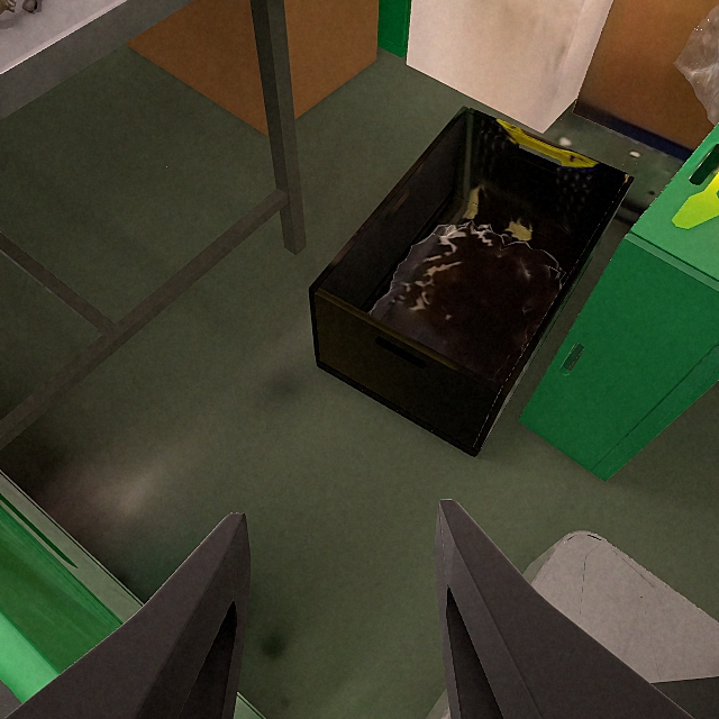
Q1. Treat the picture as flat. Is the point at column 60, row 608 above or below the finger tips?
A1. Below.

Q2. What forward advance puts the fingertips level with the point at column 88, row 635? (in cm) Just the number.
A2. 11.2

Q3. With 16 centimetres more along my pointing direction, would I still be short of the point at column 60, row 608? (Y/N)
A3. N.

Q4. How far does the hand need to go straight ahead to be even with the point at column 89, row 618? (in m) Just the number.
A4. 0.143

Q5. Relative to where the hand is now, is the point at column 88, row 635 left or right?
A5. left

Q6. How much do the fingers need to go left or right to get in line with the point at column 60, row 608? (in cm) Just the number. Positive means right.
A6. -14.1

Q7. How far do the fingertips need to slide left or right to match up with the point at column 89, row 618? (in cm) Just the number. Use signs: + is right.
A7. -14.3

